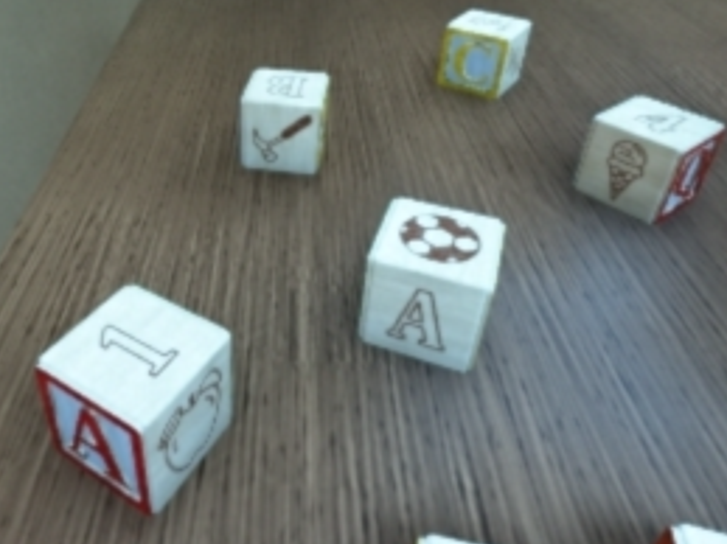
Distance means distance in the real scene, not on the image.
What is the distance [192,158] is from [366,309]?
11.1 cm

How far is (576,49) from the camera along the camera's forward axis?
36.9 centimetres

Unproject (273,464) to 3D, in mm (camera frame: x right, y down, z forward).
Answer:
(-22, 42, 151)

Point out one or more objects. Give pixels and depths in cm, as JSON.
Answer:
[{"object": "white cube", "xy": [416, 315], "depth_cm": 17.1}]

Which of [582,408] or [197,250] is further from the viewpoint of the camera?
[197,250]

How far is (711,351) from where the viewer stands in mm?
198

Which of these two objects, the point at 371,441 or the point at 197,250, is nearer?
the point at 371,441

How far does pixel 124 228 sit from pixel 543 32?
11.21 inches

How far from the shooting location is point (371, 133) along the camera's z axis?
274 millimetres

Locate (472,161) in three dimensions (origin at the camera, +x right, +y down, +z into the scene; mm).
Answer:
(40, -45, 264)

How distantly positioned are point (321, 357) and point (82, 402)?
0.069 m

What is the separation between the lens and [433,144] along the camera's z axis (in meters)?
0.272

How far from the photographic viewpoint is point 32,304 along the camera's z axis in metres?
0.175

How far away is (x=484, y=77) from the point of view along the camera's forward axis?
0.305 meters

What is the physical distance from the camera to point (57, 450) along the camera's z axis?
14.3 cm

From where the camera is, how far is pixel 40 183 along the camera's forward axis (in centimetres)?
22.1

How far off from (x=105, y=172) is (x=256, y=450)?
13.3cm
